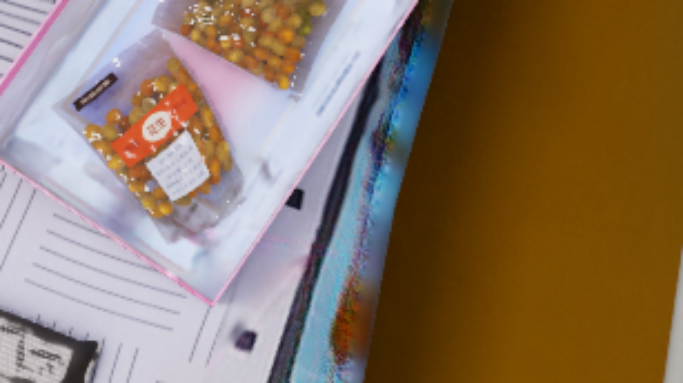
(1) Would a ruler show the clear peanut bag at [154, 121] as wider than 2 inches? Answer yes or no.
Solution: Yes
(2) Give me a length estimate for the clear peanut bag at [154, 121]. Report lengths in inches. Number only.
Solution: 5.8
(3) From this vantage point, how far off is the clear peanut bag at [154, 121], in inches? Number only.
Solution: 32.8
